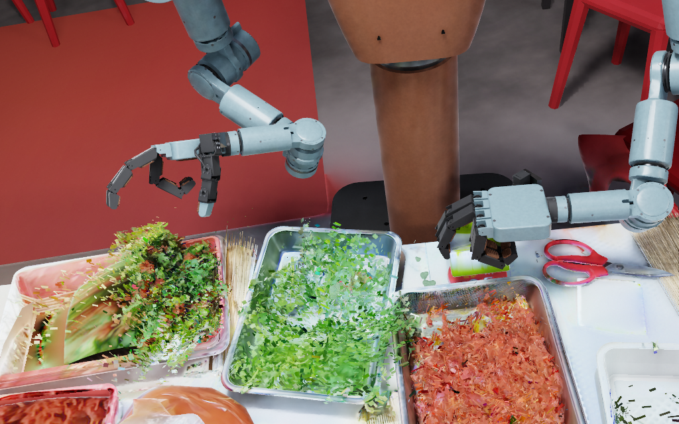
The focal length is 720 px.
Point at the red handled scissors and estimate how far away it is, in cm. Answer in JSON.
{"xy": [642, 270], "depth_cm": 124.2}
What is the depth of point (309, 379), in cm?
115.1
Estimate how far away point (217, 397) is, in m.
1.141
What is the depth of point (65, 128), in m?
2.679
